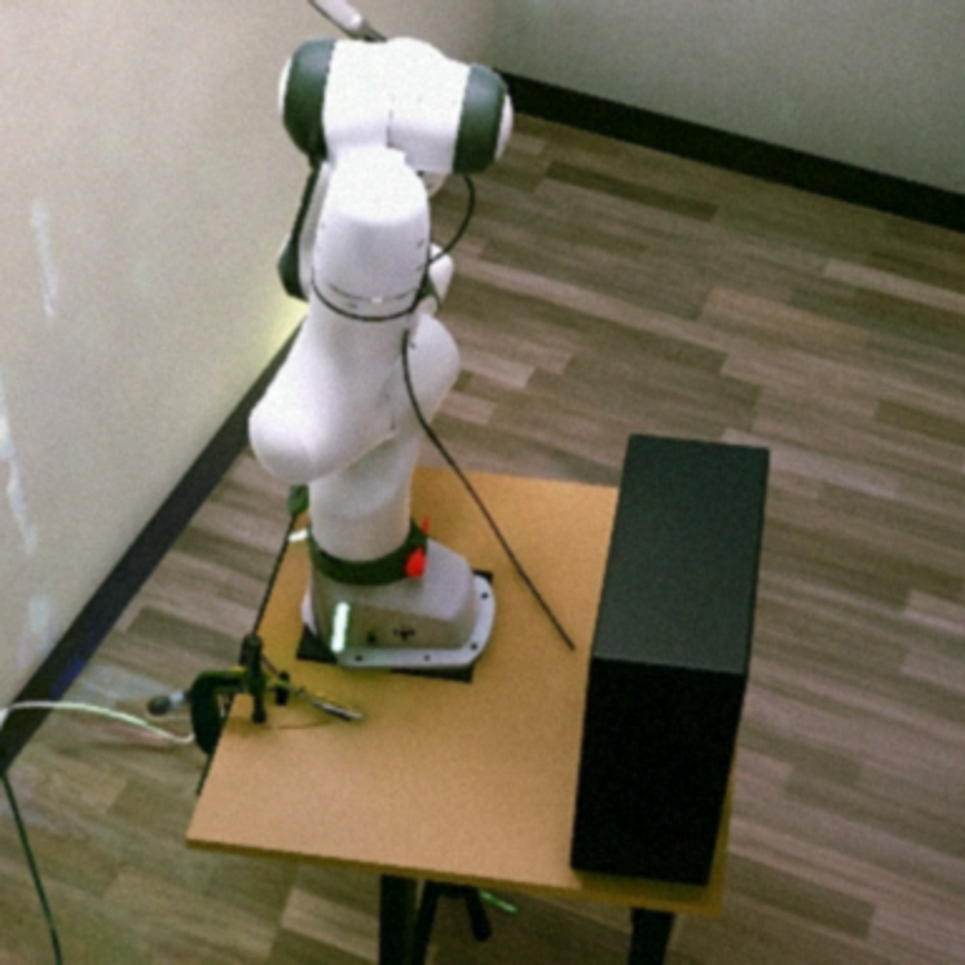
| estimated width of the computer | 0.14 meters |
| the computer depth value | 1.76 meters |
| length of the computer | 0.45 meters |
